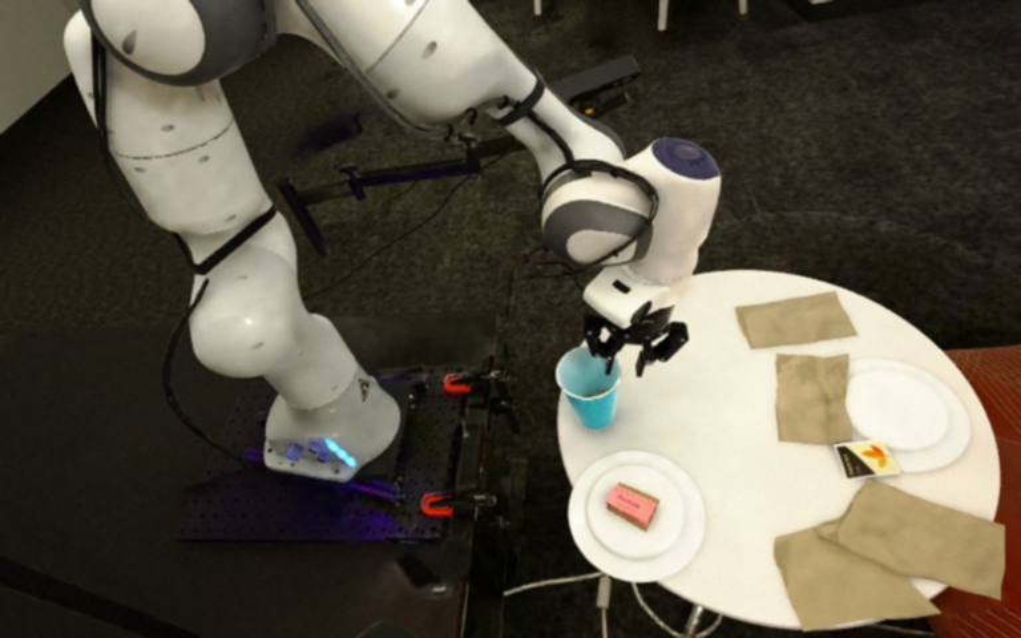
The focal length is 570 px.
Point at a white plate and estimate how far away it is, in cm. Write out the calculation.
Position in the image: (624, 541)
Opposite edges: (568, 516), (705, 516)
Size in the image = 705 − 568 = 137 px
Actual size ≈ 18.8 cm
Depth = focal length × actual size / size in the image = 570 × 18.8 / 137 = 78.2 cm
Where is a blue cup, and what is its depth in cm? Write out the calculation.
Position in the image: (573, 368)
Opposite edges: (557, 381), (616, 392)
Size in the image = √((616 − 557)² + (392 − 381)²) = 60 px
Actual size ≈ 8.8 cm
Depth = focal length × actual size / size in the image = 570 × 8.8 / 60 = 83.6 cm
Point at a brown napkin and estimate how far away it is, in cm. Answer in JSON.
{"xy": [927, 540], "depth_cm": 69.8}
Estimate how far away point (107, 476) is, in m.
1.026
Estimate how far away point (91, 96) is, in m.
0.460
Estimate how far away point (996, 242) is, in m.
1.849
